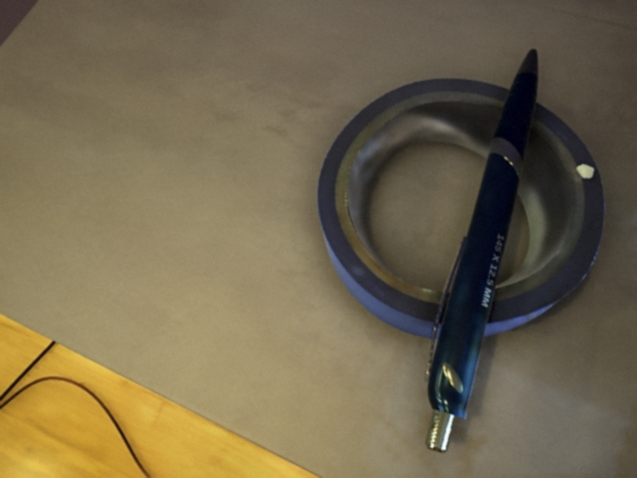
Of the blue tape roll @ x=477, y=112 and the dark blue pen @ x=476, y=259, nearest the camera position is the dark blue pen.
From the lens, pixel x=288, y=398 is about 167 millimeters away.
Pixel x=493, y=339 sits 167 millimeters from the camera.
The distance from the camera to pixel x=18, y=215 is 209 millimeters.
